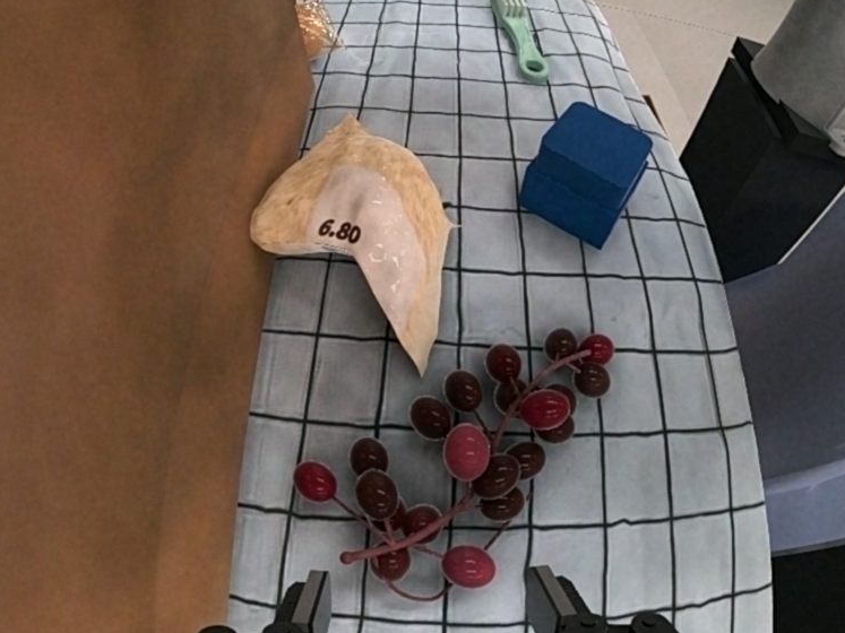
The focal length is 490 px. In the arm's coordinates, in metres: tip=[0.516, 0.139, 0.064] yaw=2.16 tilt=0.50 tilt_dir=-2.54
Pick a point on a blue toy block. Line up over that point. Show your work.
Blue toy block: at (598, 173)
Going straight down, the gripper lands at: (425, 583)
Gap right in the image ~ 0.096 m
Gap up in the image ~ 0.197 m
Image right, in the arm's axes = (cos(yaw), sin(yaw)) = (cos(2.16), sin(2.16)) = (-0.556, 0.831)
Image up, in the arm's axes = (-sin(yaw), cos(yaw)) = (-0.831, -0.556)
Move = gap right * image right + gap up * image up = 0.096 * (-0.556, 0.831) + 0.197 * (-0.831, -0.556) = (-0.217, -0.030) m
Goal = tip + move = (0.516, 0.139) + (-0.217, -0.030) = (0.299, 0.109) m
Length of the move = sqrt((-0.217)**2 + (-0.030)**2) = 0.219 m
Lined up before the move (within 0.02 m)? 0.219 >= 0.02, so no
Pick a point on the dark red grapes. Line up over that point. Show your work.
Dark red grapes: at (553, 424)
Going straight down, the gripper lands at: (425, 583)
Gap right in the image ~ 0.055 m
Gap up in the image ~ 0.068 m
Image right, in the arm's axes = (cos(yaw), sin(yaw)) = (cos(2.16), sin(2.16)) = (-0.556, 0.831)
Image up, in the arm's axes = (-sin(yaw), cos(yaw)) = (-0.831, -0.556)
Move = gap right * image right + gap up * image up = 0.055 * (-0.556, 0.831) + 0.068 * (-0.831, -0.556) = (-0.087, 0.008) m
Goal = tip + move = (0.516, 0.139) + (-0.087, 0.008) = (0.429, 0.147) m
Length of the move = sqrt((-0.087)**2 + 0.008**2) = 0.087 m
Lined up before the move (within 0.02 m)? 0.087 >= 0.02, so no
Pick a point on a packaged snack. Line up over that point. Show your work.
Packaged snack: at (312, 196)
Going straight down, the gripper lands at: (425, 583)
Gap right in the image ~ -0.059 m
Gap up in the image ~ 0.186 m
Image right, in the arm's axes = (cos(yaw), sin(yaw)) = (cos(2.16), sin(2.16)) = (-0.556, 0.831)
Image up, in the arm's axes = (-sin(yaw), cos(yaw)) = (-0.831, -0.556)
Move = gap right * image right + gap up * image up = -0.059 * (-0.556, 0.831) + 0.186 * (-0.831, -0.556) = (-0.122, -0.152) m
Goal = tip + move = (0.516, 0.139) + (-0.122, -0.152) = (0.394, -0.013) m
Length of the move = sqrt((-0.122)**2 + (-0.152)**2) = 0.195 m
Lined up before the move (within 0.02 m)? 0.195 >= 0.02, so no
